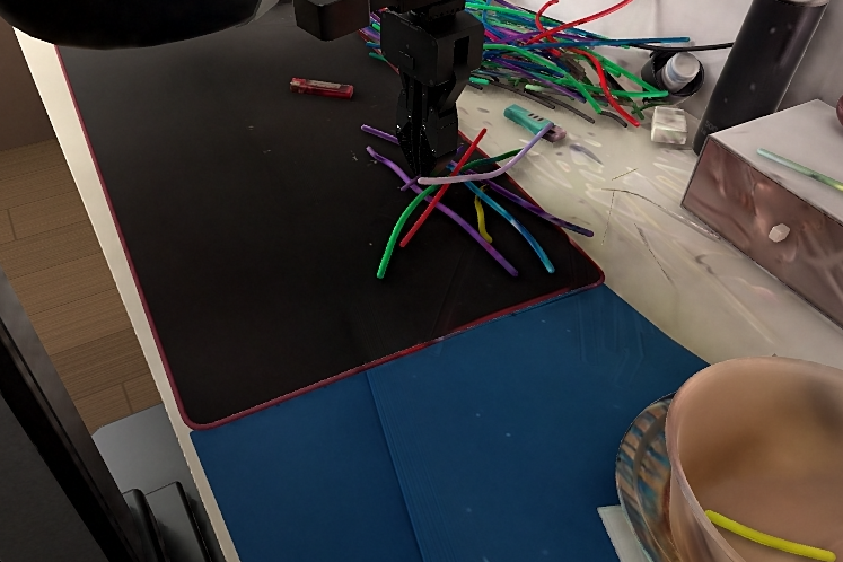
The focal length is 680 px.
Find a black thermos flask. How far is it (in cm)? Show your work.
Position in the image: (769, 61)
Opposite edges: (736, 40), (796, 69)
Span in pixels = sqrt((796 - 736)^2 + (69 - 40)^2) = 67 px
Physical span: about 6.6 cm
Distance from the camera = focal length * physical span / span in pixels = 680 * 6.6 / 67 = 67.0 cm
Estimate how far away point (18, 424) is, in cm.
48.5
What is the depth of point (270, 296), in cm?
60.8
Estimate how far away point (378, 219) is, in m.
0.686
